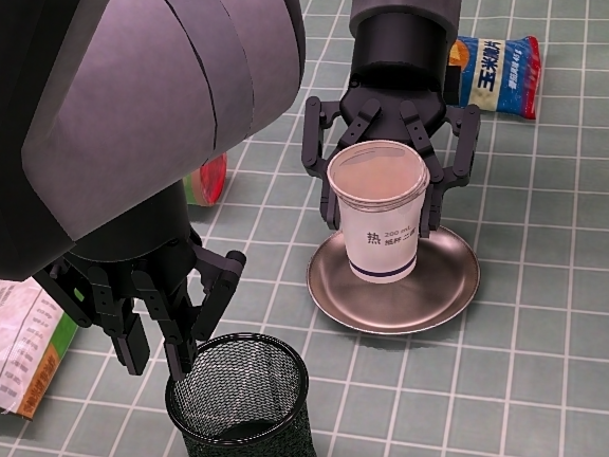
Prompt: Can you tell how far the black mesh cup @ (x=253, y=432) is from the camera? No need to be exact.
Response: 0.74 m, roughly.

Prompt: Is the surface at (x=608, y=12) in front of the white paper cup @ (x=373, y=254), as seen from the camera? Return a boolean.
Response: false

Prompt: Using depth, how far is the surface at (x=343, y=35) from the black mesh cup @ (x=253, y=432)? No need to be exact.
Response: I get 0.54 m.

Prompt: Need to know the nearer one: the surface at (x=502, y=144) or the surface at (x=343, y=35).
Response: The surface at (x=502, y=144), by the look of it.

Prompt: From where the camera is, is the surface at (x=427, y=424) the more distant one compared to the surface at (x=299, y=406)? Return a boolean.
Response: true

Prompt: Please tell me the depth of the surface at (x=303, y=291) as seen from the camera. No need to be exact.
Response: The camera is 0.84 m from the surface at (x=303, y=291).

